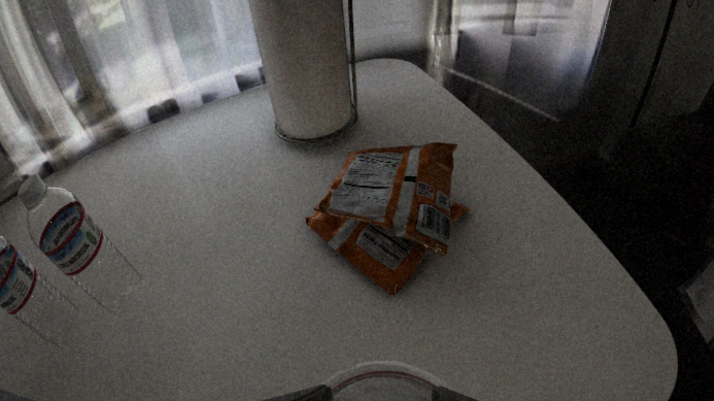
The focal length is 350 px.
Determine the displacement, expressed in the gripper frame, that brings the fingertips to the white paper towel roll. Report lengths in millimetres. left by 97, then up by 137, then forward by 384
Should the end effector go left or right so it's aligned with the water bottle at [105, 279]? left
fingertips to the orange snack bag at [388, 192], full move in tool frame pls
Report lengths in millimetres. left by 1, then down by 24, then forward by 266
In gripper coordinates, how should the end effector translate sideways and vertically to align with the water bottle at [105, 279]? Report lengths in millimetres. left by 292, then down by 77
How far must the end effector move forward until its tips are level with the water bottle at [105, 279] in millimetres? 165
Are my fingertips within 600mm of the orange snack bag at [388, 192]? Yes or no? Yes.
